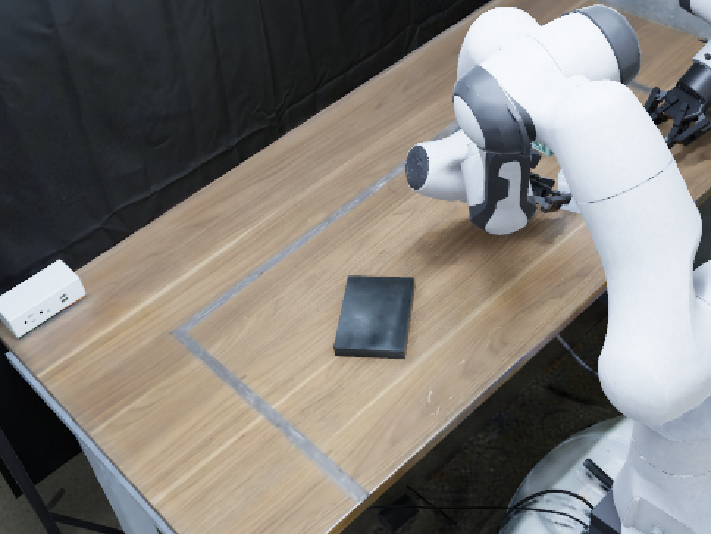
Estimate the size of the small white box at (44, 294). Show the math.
Actual span ≈ 14.6 cm
Edges: (3, 322), (76, 274)
Span in the image = √((76 - 3)² + (322 - 274)²) = 87 px
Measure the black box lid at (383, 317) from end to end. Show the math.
Actual span ≈ 11.8 cm
Edges: (340, 312), (411, 321)
Span in the image = √((411 - 340)² + (321 - 312)²) = 72 px
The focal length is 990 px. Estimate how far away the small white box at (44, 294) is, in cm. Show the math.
Distance = focal length · actual span / span in the image = 990 · 14.6 / 87 = 166.1 cm
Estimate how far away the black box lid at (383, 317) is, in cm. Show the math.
Distance = focal length · actual span / span in the image = 990 · 11.8 / 72 = 162.2 cm
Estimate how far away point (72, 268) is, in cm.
182.0
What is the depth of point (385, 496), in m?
2.376
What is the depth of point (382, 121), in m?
2.033
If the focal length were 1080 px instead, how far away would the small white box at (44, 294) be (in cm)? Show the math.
Distance = focal length · actual span / span in the image = 1080 · 14.6 / 87 = 181.2 cm
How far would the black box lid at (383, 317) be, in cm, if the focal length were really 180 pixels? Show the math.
Distance = focal length · actual span / span in the image = 180 · 11.8 / 72 = 29.5 cm
